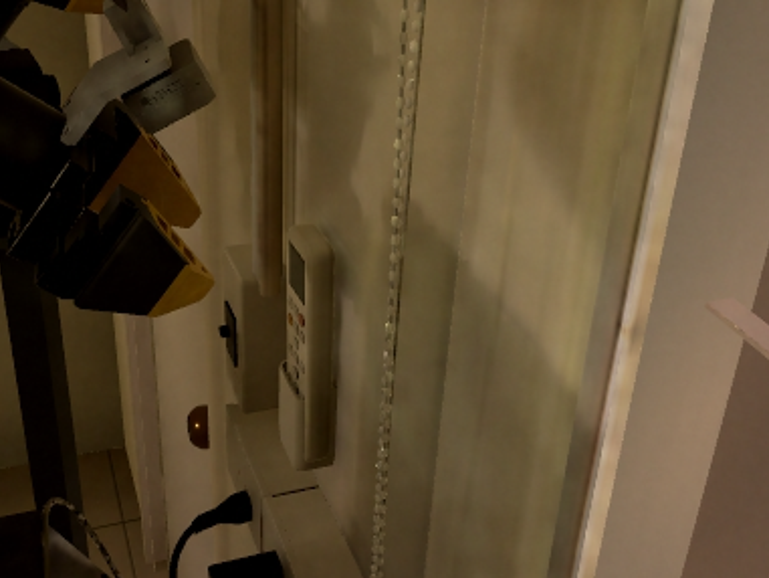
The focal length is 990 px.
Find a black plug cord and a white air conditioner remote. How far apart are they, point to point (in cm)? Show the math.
Black plug cord: pixel (231, 514), depth: about 76.5 cm
White air conditioner remote: pixel (311, 364), depth: about 64.5 cm
Gap in the image plane: about 14.6 cm
Depth gap = 76.5 - 64.5 = 12.0 cm
Total distance = sqrt(gap in the image plane^2 + depth gap^2) = sqrt(14.6^2 + 12.0^2) = 18.9 cm
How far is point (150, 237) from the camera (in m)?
0.489
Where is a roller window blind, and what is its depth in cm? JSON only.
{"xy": [390, 312], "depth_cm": 38.9}
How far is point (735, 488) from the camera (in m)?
0.389
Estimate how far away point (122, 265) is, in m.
0.492
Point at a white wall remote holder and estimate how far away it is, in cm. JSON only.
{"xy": [295, 447], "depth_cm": 68.2}
